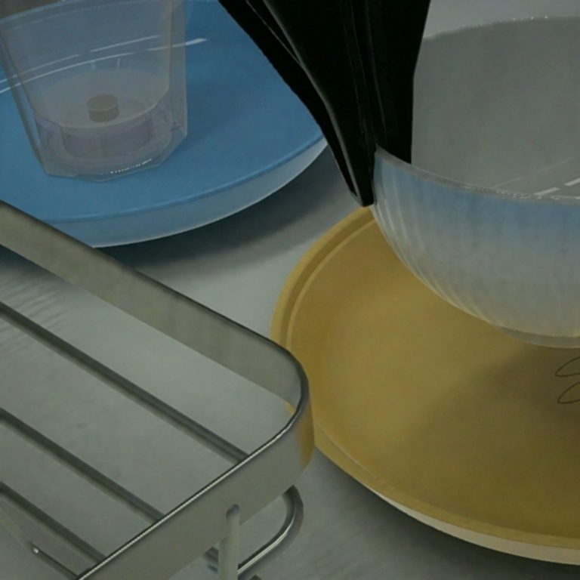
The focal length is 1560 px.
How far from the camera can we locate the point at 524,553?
1.300 ft

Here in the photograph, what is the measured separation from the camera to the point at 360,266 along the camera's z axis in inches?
20.08

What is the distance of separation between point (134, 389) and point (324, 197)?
23.0 cm

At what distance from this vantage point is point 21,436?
0.40 meters

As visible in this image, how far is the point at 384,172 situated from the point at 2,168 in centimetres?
26.7

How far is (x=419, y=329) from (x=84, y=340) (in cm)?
11.2

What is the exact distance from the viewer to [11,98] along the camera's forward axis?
66.6 centimetres

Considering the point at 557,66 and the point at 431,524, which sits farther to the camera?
the point at 557,66

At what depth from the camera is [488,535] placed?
387 millimetres

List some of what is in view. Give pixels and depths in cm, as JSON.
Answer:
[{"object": "metal wire dish rack", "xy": [170, 552], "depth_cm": 28.3}]

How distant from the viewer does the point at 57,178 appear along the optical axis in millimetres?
603

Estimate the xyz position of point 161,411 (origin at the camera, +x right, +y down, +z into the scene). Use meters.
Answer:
(-0.029, 0.028, 0.358)

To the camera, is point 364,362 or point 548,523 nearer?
point 548,523

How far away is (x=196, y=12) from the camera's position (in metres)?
0.68

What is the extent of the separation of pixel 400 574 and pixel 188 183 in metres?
0.22

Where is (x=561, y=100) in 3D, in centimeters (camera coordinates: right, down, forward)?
(8.1, -5.6, 46.4)

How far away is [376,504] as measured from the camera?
44.0cm

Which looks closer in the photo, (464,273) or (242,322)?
(464,273)
